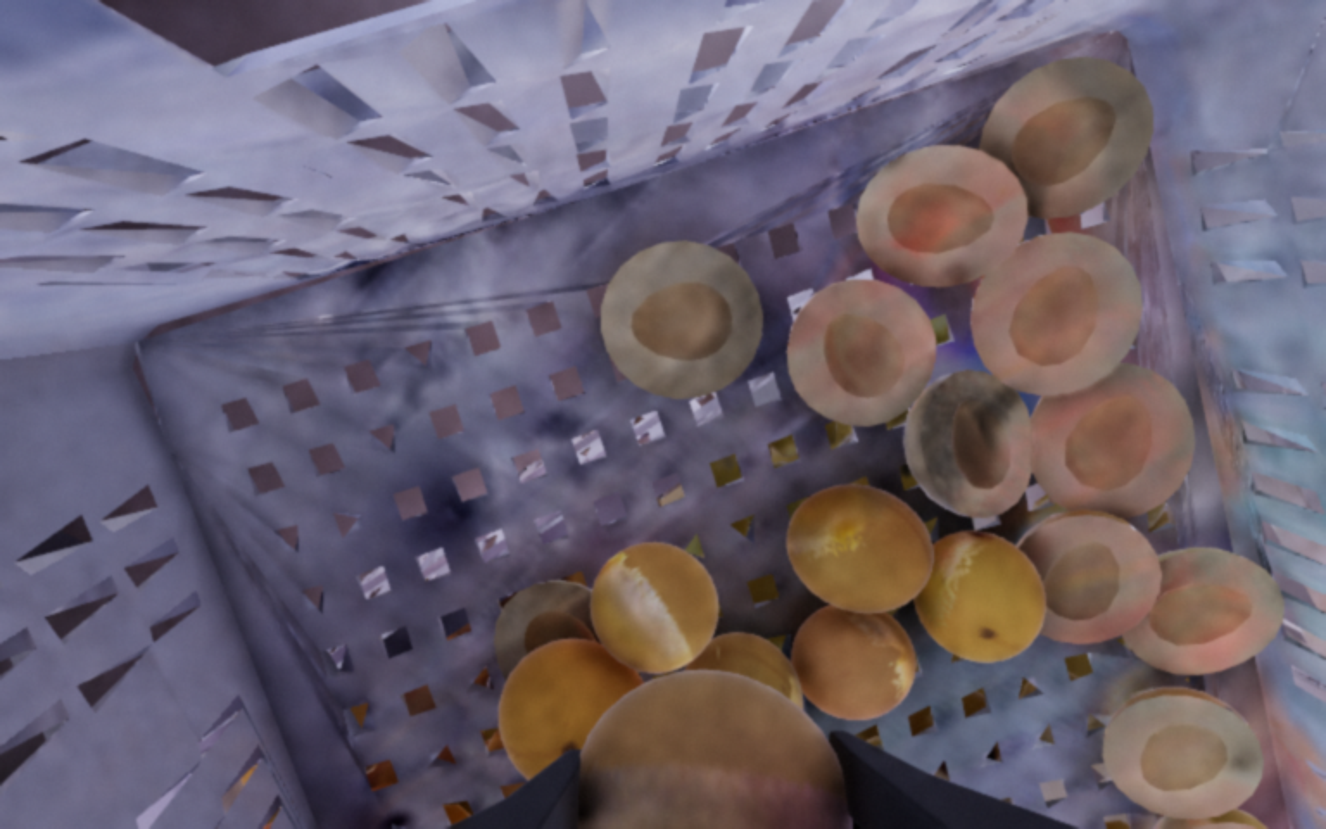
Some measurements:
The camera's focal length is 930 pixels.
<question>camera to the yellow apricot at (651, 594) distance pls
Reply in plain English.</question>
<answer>Roughly 25.8 cm.</answer>
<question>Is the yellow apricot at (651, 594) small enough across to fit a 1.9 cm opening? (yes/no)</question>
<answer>no</answer>
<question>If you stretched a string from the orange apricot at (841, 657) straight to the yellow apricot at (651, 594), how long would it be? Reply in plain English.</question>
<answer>About 6.7 cm.</answer>
